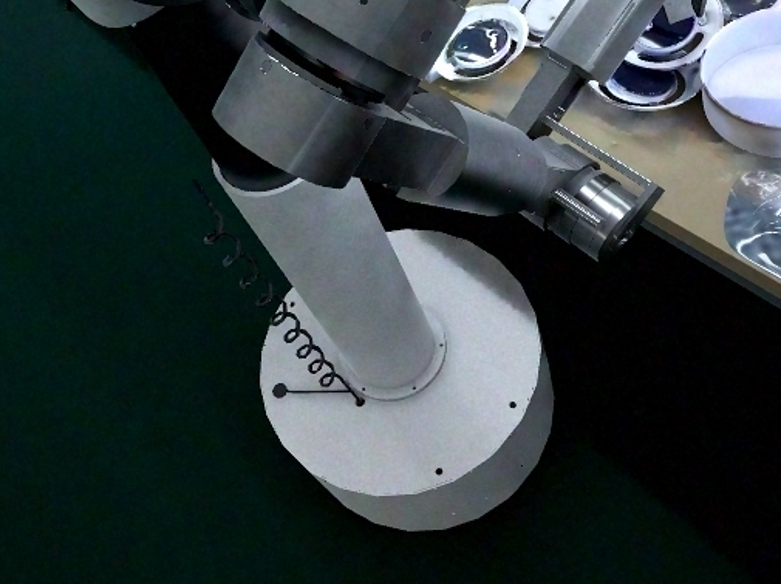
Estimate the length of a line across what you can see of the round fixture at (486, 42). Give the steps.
True span: about 12.9 cm
Edge pixels: (464, 81), (509, 4)
Span in pixels = sqrt((509 - 464)^2 + (81 - 4)^2) = 89 px
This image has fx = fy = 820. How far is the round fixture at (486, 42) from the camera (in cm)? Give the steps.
Depth = focal length * true span / span in pixels = 820 * 12.9 / 89 = 118.9 cm
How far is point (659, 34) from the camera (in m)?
1.013
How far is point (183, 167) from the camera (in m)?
2.336
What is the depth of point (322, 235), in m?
1.048
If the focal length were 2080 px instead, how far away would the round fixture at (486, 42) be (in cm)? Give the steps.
Depth = focal length * true span / span in pixels = 2080 * 12.9 / 89 = 301.5 cm
